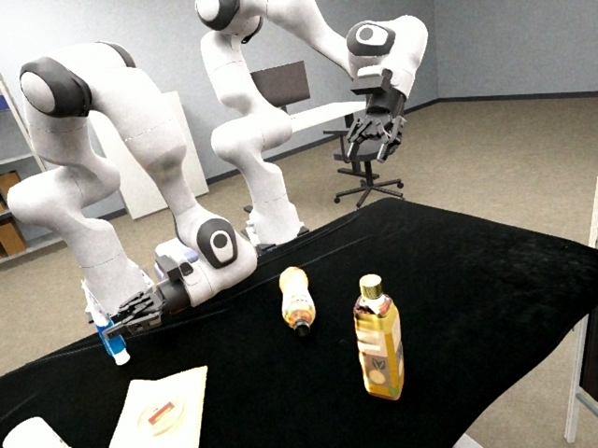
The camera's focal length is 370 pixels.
Distance of the surface at (307, 1) from the lens?
a. 127.2 cm b. 90.1 cm

b

Guess how far the yellow drink bottle located at (375, 343) is from the lens.
a. 26.1 cm b. 53.7 cm

b

Is the surface at (397, 213) farther from the camera than the surface at (328, 43), or is it the other way around?
a. the surface at (328, 43) b. the surface at (397, 213)

b

Estimate the true distance between the surface at (328, 43) and the yellow drink bottle located at (375, 343).
a. 78.2 cm b. 128.5 cm c. 211.4 cm

a

